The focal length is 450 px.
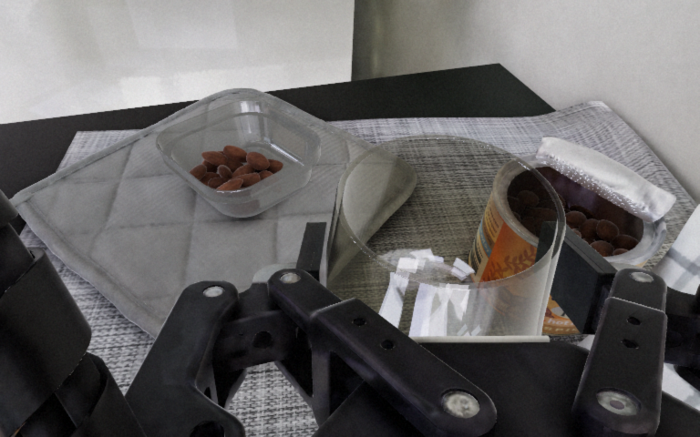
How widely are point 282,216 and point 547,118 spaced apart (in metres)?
0.264

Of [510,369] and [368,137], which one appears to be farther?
[368,137]

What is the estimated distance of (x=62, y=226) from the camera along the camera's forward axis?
0.283 metres

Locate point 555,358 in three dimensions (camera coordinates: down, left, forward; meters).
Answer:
(0.029, -0.042, 0.093)

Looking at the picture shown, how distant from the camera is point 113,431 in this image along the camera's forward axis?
0.051 metres

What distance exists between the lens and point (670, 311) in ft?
0.375

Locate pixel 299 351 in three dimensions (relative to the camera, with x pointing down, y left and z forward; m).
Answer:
(0.036, 0.013, 0.120)

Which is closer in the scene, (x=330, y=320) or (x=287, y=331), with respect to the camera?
(x=330, y=320)

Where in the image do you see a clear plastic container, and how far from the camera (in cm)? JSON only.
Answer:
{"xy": [286, 147], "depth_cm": 33.3}

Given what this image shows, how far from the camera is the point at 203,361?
3.59 inches

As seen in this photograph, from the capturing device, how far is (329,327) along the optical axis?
0.304 ft

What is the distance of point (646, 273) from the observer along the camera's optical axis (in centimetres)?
12.0

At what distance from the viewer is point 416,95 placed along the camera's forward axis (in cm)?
43.8

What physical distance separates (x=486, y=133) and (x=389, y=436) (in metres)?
0.351

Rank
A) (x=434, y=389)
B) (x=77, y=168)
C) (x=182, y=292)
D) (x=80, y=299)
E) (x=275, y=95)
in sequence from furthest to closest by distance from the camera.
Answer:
(x=275, y=95) > (x=77, y=168) > (x=80, y=299) > (x=182, y=292) > (x=434, y=389)

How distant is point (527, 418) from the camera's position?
0.258ft

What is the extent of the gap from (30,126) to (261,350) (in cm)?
37.4

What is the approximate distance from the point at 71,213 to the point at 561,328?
0.302 metres
